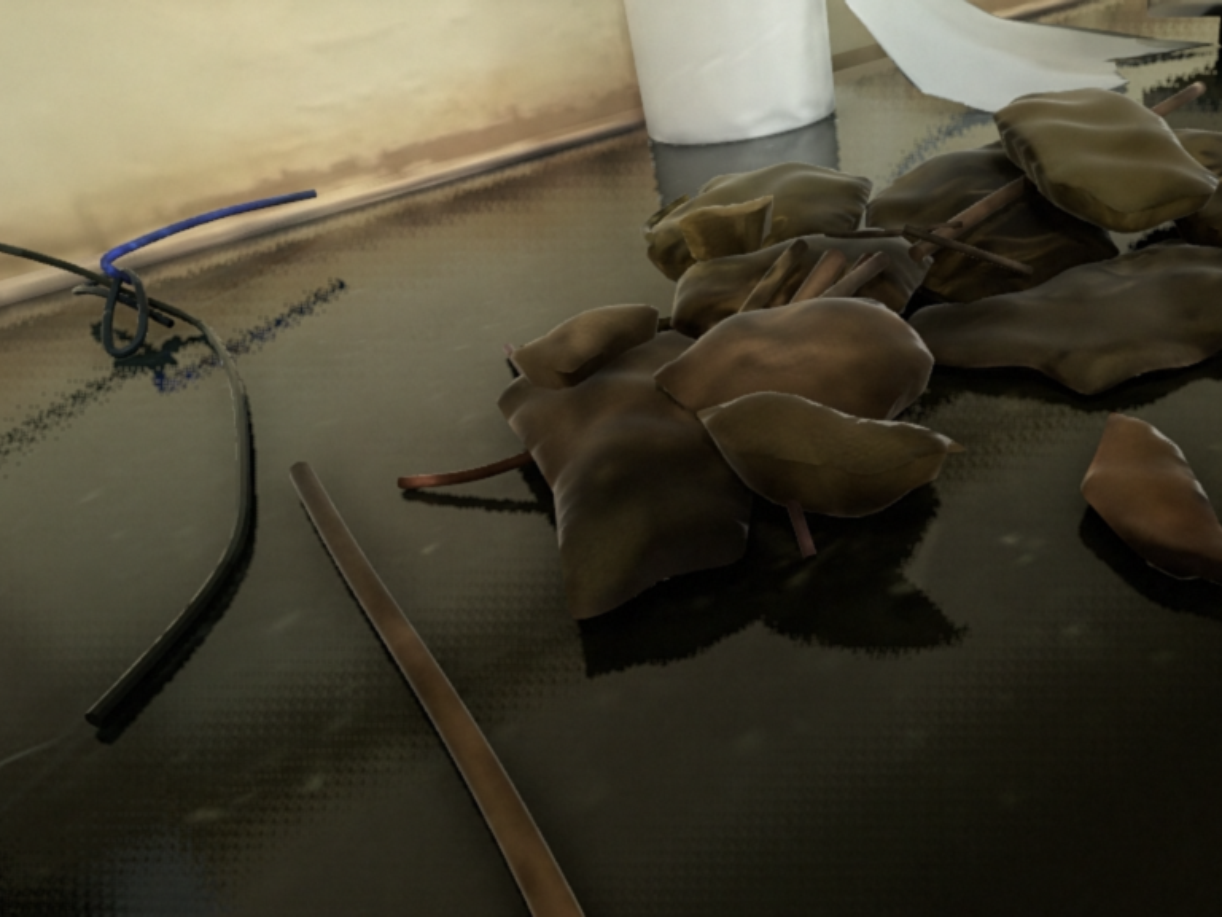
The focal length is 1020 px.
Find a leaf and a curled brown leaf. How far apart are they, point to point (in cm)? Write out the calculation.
Leaf: pixel (810, 459), depth ≈ 14.2 cm
Curled brown leaf: pixel (1140, 511), depth ≈ 13.9 cm
Gap across the image ≈ 4.5 cm
Depth gap = 14.2 - 13.9 = 0.3 cm
Straight-line distance = √(gap across the image² + depth gap²) = √(4.5² + 0.3²) = 4.5 cm
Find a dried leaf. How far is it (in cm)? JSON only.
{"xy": [1192, 312], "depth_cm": 18.8}
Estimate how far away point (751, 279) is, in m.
0.206
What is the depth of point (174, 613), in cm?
16.5
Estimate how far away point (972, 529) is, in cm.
15.0
